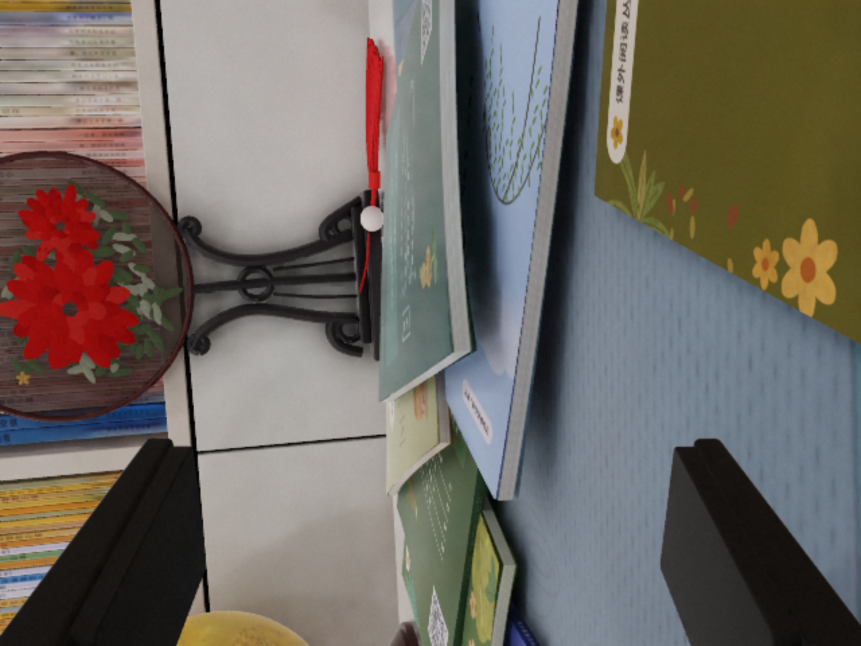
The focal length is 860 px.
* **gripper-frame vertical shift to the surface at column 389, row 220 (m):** down: 0.052
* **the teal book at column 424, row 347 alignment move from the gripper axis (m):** left: 0.003 and down: 0.064
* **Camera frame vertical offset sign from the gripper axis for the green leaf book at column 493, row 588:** down
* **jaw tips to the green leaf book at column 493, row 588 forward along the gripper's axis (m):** 0.181
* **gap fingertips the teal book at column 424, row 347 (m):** 0.219
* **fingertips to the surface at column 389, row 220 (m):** 0.370
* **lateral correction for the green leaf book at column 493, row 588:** right
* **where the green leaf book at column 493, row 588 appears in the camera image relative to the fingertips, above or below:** below
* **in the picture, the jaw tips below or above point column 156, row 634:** above
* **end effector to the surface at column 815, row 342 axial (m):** 0.036
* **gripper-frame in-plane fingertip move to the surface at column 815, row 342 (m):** right: 0.072 and up: 0.012
